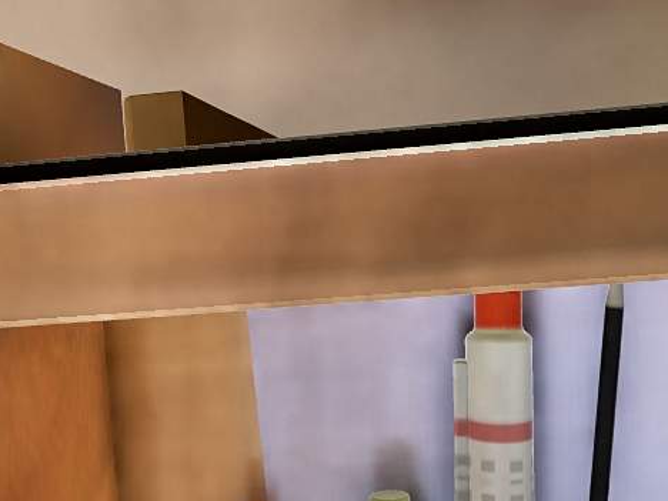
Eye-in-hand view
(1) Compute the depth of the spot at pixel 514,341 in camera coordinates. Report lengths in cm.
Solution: Its depth is about 15.9 centimetres.
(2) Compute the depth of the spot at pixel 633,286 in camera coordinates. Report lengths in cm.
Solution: Its depth is about 16.7 centimetres.
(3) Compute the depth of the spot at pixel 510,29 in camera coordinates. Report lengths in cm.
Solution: Its depth is about 66.2 centimetres.
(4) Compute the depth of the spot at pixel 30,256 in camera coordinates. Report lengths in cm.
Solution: Its depth is about 10.2 centimetres.
